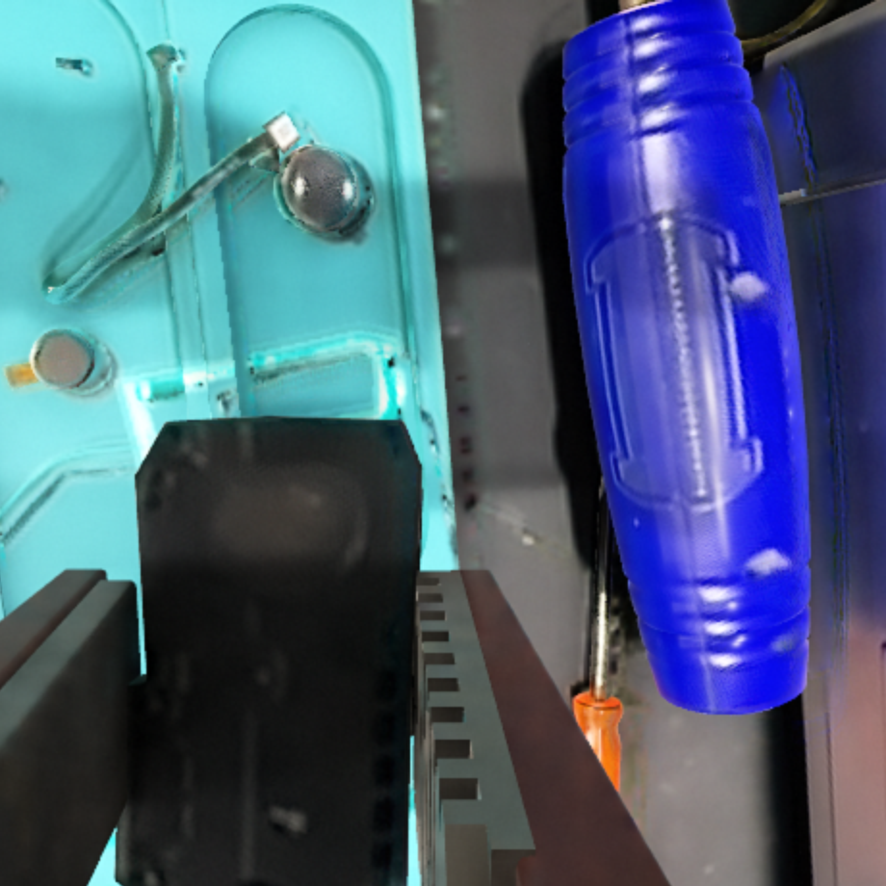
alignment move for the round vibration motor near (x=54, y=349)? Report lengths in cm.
4.4 left; 2.3 up

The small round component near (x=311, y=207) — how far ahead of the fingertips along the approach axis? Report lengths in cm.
8.7

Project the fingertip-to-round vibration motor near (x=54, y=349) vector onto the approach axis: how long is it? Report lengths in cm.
7.3

